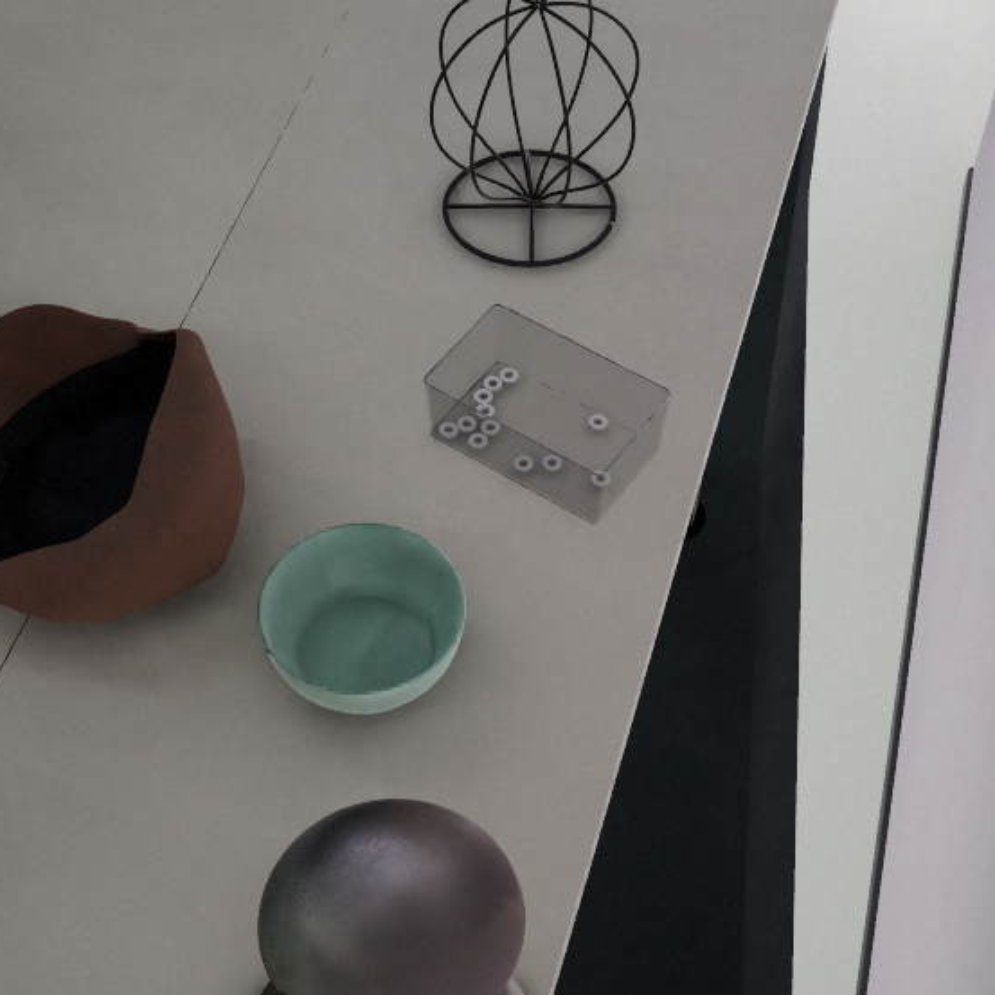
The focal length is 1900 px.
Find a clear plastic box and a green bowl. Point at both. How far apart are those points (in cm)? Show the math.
Clear plastic box: at (546, 450), depth ≈ 126.2 cm
Green bowl: at (349, 654), depth ≈ 123.1 cm
Difference across the image ≈ 18.5 cm
Depth difference = 126.2 - 123.1 = 3.1 cm
Straight-line distance = sqrt(difference across the image^2 + depth difference^2) = sqrt(18.5^2 + 3.1^2) = 18.8 cm
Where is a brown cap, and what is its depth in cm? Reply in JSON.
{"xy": [63, 484], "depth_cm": 132.2}
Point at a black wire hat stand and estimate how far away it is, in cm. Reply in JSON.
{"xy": [524, 153], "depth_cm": 146.8}
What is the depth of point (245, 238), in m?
1.469
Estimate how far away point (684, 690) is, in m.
2.123
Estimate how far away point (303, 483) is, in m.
1.323
